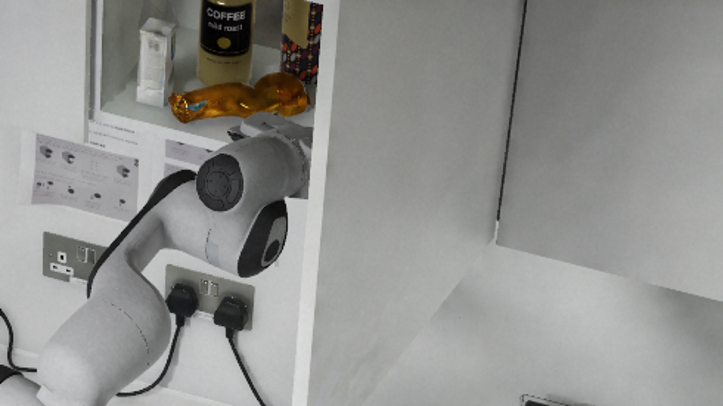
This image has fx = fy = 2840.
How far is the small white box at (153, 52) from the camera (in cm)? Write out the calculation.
True size ≈ 5.1 cm
Endpoints: (138, 51), (174, 54)
Size in the image = sqrt((174 - 138)^2 + (54 - 51)^2) = 36 px
Depth = focal length * true size / size in the image = 2840 * 5.1 / 36 = 402.3 cm
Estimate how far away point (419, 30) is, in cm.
328.9
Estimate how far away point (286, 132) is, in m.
3.63
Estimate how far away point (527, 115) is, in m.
3.72
